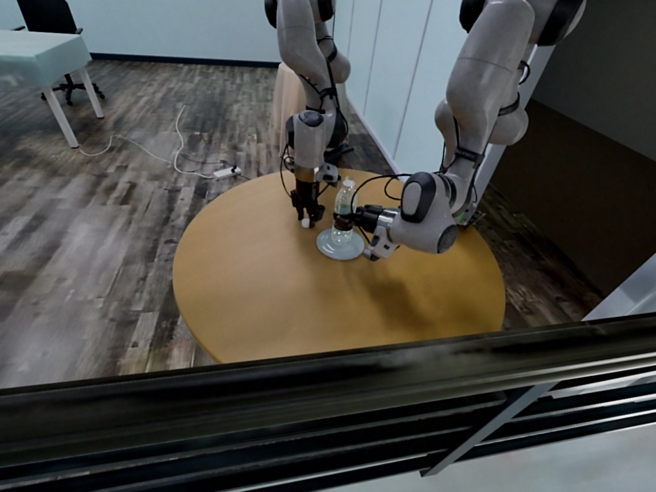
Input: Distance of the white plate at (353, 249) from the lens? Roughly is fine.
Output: 97 cm
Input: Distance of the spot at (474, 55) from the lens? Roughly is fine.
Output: 55 cm
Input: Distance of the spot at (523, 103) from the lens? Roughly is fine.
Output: 154 cm
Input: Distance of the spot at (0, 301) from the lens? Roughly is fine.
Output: 162 cm
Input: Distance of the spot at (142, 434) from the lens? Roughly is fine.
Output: 38 cm
